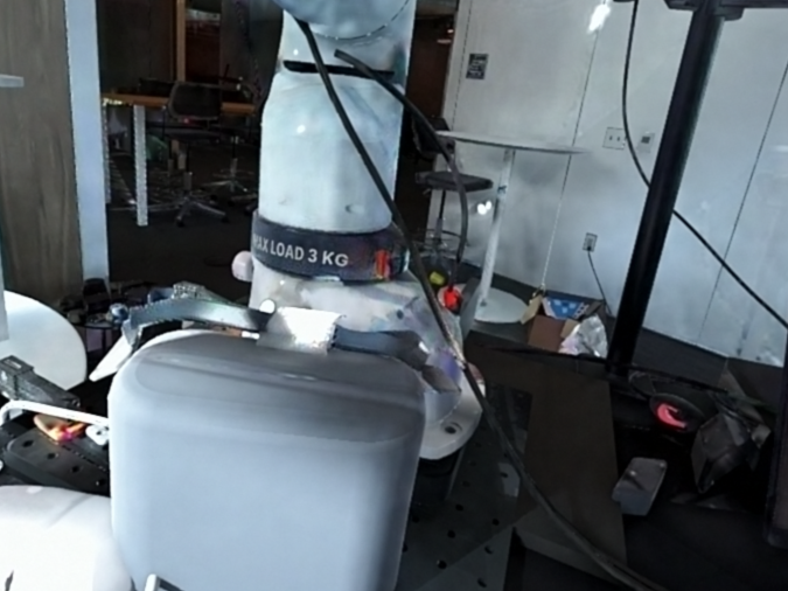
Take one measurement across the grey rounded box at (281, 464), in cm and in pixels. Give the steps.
Actual span ~ 15.3 cm
Endpoints: (109, 445), (414, 480)
Span in the image = sqrt((414 - 109)**2 + (480 - 445)**2) = 307 px
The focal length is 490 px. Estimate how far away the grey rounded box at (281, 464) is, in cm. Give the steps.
Depth = focal length * actual span / span in the image = 490 * 15.3 / 307 = 24.4 cm
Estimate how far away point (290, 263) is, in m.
0.366
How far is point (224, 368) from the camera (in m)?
0.269
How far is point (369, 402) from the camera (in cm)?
25.4
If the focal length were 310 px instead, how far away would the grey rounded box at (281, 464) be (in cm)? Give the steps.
Depth = focal length * actual span / span in the image = 310 * 15.3 / 307 = 15.4 cm
